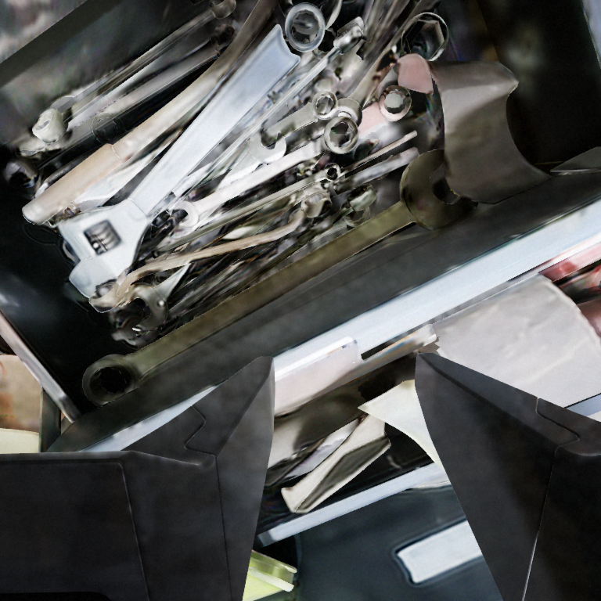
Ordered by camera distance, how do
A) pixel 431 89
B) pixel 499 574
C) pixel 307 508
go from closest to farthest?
pixel 499 574 → pixel 307 508 → pixel 431 89

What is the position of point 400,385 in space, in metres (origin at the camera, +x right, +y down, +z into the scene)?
(0.045, 0.038, 0.179)

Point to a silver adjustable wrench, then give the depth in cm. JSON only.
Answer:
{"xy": [91, 235], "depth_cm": 27.5}

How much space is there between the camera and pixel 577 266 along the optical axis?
190mm

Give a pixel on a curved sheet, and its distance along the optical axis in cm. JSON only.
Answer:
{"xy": [485, 153], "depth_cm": 22.2}

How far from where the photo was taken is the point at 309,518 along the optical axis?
20.6cm

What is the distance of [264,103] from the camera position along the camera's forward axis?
0.287 m

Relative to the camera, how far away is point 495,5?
248 mm

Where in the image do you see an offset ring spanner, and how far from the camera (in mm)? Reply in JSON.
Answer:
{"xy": [313, 206], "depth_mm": 261}

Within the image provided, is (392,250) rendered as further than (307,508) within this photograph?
Yes

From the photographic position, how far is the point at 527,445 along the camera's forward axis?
0.062 meters

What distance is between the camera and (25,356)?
0.776 ft

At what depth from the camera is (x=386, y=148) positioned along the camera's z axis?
10.29 inches

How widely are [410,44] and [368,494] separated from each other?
268mm

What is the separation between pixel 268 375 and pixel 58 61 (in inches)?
10.20

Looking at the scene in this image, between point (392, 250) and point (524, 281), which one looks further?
point (392, 250)

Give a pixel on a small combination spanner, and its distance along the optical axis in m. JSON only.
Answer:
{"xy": [195, 206], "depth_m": 0.277}

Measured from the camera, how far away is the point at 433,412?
94mm

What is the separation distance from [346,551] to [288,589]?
0.038 m

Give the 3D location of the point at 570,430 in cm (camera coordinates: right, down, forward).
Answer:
(4.1, 2.0, 6.1)

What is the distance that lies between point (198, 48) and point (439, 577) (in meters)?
0.355
